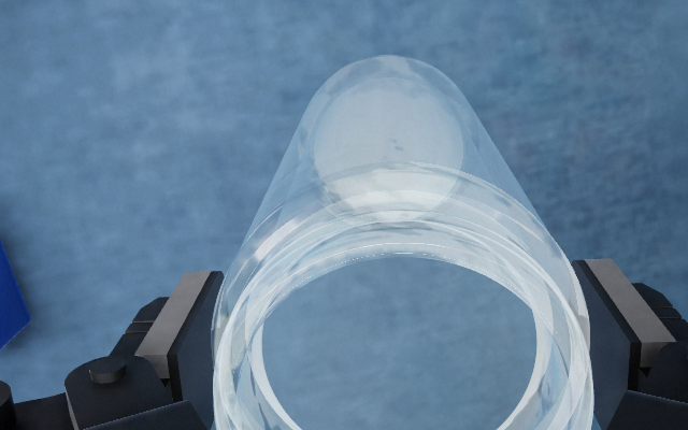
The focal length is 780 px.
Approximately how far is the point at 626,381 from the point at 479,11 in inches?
8.16

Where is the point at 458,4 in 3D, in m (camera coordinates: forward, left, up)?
(0.296, -0.043, 0.080)

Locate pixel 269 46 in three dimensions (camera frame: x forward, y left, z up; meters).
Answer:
(0.304, 0.029, 0.065)

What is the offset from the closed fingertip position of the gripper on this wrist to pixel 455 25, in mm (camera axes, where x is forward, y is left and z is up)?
(145, -32, 91)

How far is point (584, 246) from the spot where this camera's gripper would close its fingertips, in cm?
18.9

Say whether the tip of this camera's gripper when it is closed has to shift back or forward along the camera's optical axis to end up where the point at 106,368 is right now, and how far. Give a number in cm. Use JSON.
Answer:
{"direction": "back", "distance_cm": 4.5}

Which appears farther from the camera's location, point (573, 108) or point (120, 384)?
point (573, 108)

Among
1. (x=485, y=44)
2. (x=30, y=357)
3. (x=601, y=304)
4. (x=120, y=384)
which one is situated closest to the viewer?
(x=120, y=384)

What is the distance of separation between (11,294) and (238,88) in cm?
13.1

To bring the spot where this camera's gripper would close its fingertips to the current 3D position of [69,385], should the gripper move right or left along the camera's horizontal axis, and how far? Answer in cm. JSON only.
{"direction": "left", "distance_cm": 4.8}

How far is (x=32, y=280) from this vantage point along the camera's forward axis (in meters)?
0.338

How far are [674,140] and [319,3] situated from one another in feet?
0.485

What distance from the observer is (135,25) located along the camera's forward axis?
0.305m

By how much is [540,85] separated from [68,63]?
18.6cm

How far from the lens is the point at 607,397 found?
126mm

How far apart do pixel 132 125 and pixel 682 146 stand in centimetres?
21.8

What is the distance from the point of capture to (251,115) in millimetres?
313

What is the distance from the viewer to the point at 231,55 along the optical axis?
30.6 centimetres

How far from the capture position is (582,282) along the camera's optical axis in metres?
0.141

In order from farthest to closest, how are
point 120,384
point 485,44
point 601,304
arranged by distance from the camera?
1. point 485,44
2. point 601,304
3. point 120,384

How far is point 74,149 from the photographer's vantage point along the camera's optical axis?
0.321 m

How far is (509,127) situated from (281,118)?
9.0cm

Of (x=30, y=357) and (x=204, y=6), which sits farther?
(x=30, y=357)

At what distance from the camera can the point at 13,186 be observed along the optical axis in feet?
1.072

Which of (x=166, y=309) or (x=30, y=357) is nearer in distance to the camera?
(x=166, y=309)

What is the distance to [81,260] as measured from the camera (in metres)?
0.334

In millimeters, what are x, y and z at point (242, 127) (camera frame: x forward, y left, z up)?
(314, 41, 35)
